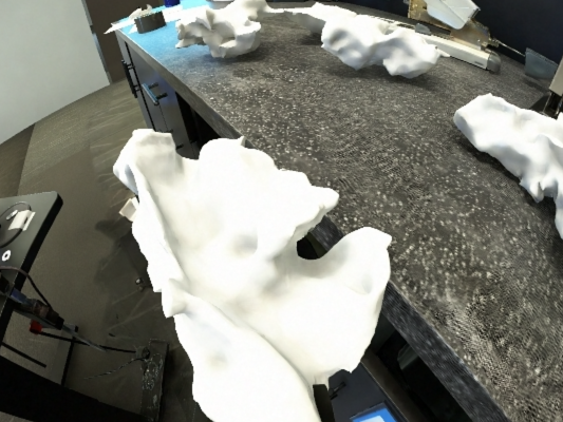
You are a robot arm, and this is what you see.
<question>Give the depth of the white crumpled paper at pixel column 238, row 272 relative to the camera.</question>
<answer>109 mm</answer>
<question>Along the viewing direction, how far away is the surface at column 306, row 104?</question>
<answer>293 mm</answer>
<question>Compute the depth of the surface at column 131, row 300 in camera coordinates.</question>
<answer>1080 mm</answer>
